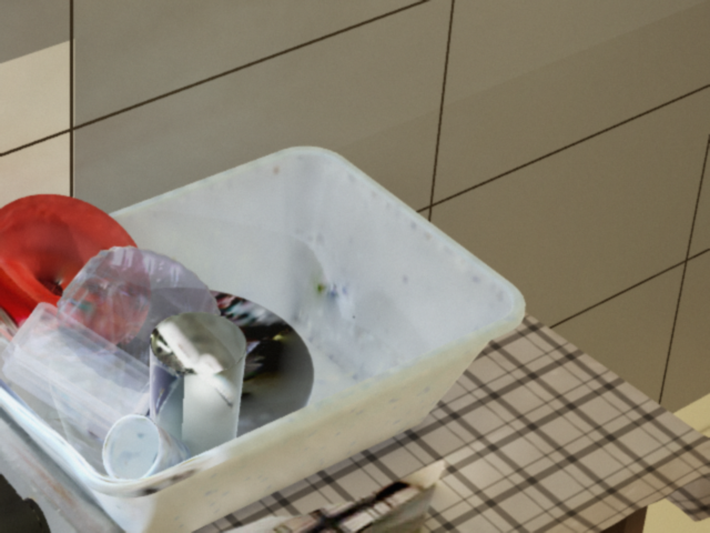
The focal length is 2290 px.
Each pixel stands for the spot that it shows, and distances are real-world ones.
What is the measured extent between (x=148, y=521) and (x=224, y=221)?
18.18 inches

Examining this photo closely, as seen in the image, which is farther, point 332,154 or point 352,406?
point 332,154

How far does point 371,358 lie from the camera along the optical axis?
8.521ft

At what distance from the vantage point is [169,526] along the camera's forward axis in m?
2.312

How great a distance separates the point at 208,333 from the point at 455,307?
0.344 meters

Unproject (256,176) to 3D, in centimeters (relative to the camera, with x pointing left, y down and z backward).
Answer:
(11.2, -10.3, -261.9)

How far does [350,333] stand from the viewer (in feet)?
8.598

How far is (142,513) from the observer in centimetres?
223.3

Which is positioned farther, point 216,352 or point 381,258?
point 381,258

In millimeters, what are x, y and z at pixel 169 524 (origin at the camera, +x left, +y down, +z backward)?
(187, 260, -2306)

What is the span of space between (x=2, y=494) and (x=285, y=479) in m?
0.818

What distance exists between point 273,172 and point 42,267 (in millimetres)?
321

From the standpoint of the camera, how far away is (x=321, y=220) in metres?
2.654

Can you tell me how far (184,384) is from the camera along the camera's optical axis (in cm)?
220.4

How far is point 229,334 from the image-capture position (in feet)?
7.443

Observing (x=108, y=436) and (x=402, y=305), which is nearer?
(x=108, y=436)

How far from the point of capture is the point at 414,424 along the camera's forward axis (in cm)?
252.8
